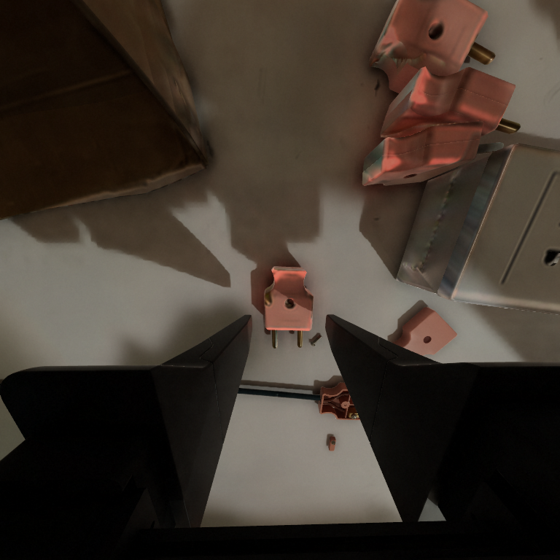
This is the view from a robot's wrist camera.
### up or down in the cam view to aim at the pink plug located at (281, 296)
Up

### up or down in the cam view to aim at the surface at (179, 139)
Up

### up or down in the cam view to aim at the pink plug cover located at (434, 330)
Down

### up or down in the cam view to aim at the dark cable located at (291, 395)
Down

### up or down in the cam view to aim at the surface at (30, 30)
Up

### up or down in the cam view to aim at the surface at (138, 171)
Up

